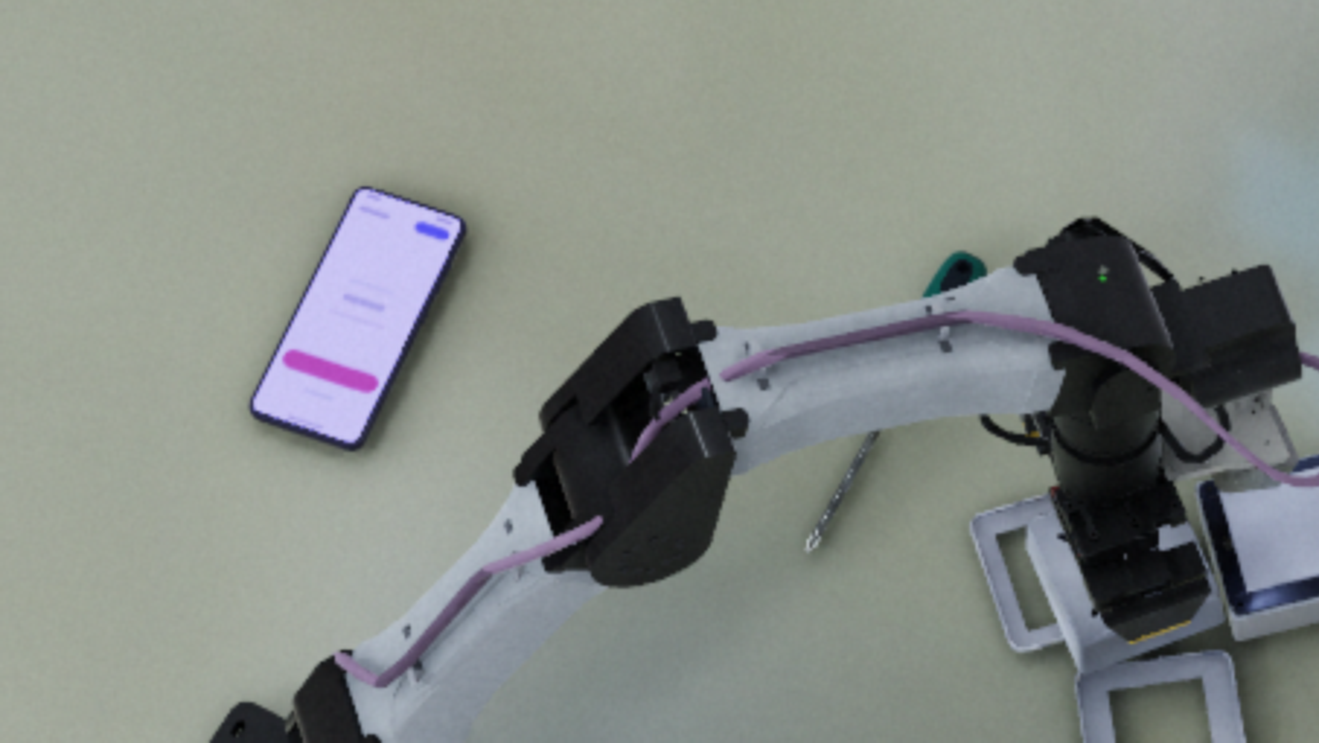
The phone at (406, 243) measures 0.07 m across.
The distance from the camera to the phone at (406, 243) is 3.10 m.
